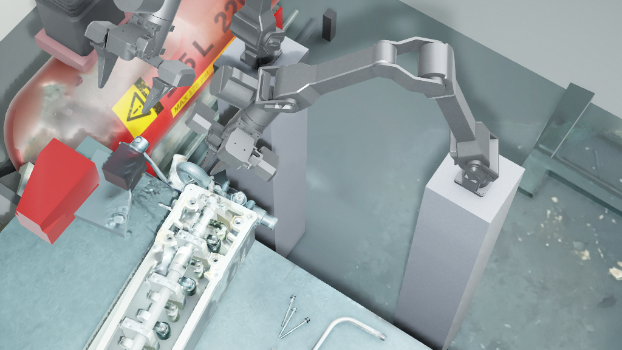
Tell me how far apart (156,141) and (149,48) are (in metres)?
1.004

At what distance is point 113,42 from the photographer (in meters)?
1.582

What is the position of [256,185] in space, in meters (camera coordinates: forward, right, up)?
(2.426, -0.128, -0.024)

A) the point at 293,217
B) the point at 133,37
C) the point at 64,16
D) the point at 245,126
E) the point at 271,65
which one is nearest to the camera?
the point at 133,37

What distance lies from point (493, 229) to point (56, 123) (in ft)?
3.414

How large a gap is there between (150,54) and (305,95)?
0.886 ft

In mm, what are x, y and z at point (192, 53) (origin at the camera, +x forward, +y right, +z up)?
(2575, -296, 305)

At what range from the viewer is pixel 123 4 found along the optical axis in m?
1.545

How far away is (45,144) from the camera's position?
2393mm

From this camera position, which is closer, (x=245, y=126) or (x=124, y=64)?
(x=245, y=126)

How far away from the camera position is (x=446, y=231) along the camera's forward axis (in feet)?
6.701

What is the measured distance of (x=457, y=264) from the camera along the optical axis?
2124 mm

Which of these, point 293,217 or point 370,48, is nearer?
point 370,48

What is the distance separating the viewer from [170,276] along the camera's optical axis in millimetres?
1697

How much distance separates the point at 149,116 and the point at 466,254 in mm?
885

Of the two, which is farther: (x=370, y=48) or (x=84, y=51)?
(x=84, y=51)

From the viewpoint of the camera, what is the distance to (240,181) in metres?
2.466

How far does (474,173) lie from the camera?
72.71 inches

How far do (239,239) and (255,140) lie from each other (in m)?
0.175

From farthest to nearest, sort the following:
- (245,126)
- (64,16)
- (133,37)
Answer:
1. (64,16)
2. (245,126)
3. (133,37)

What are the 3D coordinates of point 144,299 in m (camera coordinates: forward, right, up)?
(1.756, -0.285, -0.213)

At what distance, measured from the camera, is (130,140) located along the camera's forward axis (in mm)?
2474

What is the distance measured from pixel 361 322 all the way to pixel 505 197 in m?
0.381
